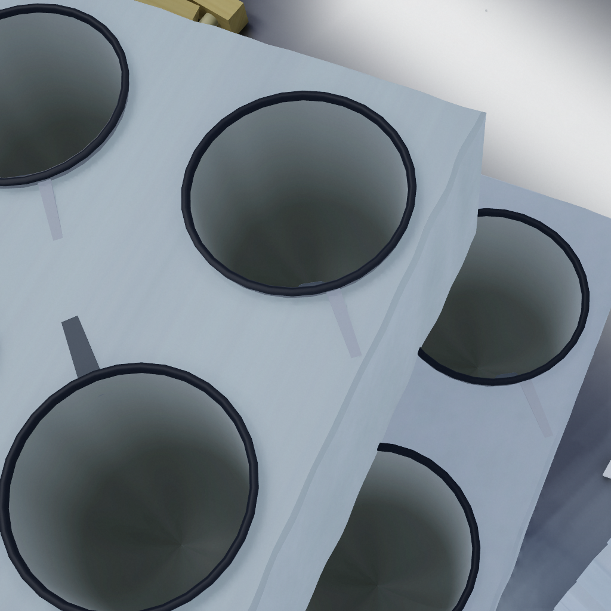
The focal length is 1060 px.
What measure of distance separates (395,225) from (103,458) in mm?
90

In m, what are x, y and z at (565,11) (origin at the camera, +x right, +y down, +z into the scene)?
(0.152, -0.172, 0.619)

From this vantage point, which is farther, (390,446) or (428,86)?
(428,86)

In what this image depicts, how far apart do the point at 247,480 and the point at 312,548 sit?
23 mm

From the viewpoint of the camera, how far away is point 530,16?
2.034 ft

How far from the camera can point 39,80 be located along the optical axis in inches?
11.16

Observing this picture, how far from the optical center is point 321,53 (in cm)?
62.2

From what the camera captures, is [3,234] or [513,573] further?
[513,573]

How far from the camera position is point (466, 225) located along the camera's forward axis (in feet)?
0.89

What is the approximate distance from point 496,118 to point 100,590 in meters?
0.42

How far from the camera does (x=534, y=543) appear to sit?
49.5 centimetres

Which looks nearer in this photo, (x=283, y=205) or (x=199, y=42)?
(x=199, y=42)

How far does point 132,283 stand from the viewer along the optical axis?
23.0 centimetres

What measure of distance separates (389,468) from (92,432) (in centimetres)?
8.3

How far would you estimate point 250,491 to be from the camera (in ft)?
0.67

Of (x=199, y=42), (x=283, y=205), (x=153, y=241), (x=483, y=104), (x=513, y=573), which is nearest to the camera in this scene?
(x=153, y=241)

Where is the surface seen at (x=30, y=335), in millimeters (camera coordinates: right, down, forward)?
(-59, 6, 227)

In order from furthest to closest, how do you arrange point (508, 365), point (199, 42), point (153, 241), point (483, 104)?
point (483, 104)
point (508, 365)
point (199, 42)
point (153, 241)

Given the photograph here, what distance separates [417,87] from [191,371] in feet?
1.38

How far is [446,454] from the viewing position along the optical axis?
26.7cm

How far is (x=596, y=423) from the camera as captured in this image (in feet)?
1.69

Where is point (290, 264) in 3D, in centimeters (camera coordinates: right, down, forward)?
(-0.4, -1.1, 28.5)

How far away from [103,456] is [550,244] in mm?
133
